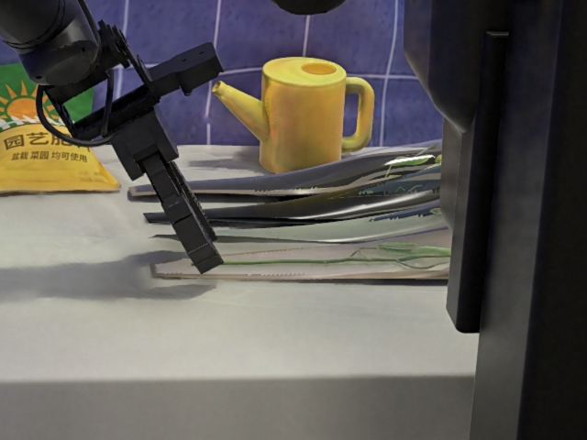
The camera depth at the yellow watering can located at (292, 130) is 300 cm.
The camera depth at point (448, 29) is 229 cm.
The camera depth at point (484, 300) is 236 cm.
The camera depth at point (471, 170) is 233 cm.
The camera depth at point (382, 357) is 259 cm.
